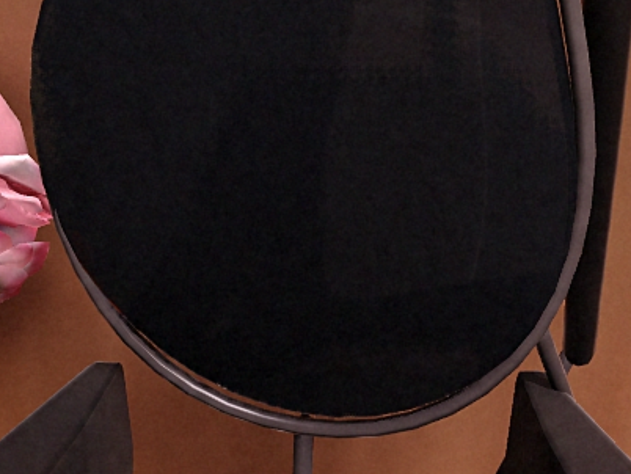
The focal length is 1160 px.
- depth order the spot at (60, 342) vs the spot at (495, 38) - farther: The spot at (60, 342)
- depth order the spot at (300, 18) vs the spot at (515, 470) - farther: The spot at (515, 470)
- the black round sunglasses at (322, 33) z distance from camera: 88 mm
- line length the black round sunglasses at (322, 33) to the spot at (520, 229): 22 mm
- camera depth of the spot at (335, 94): 90 mm
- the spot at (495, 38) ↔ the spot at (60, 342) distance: 137 mm
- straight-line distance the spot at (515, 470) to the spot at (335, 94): 46 mm
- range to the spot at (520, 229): 92 mm
